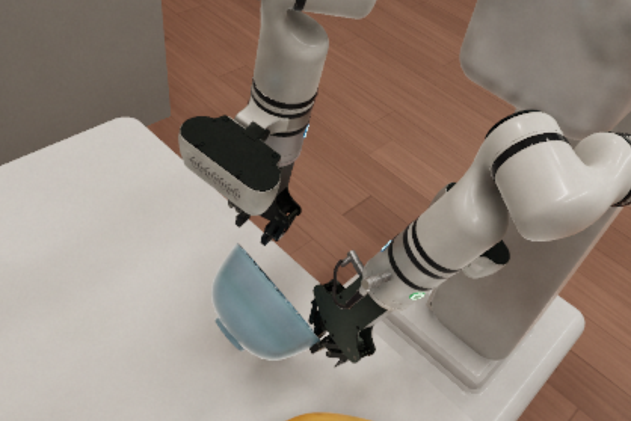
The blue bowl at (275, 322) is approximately 4.8 in in width.
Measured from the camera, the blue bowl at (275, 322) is 23.4 in away.
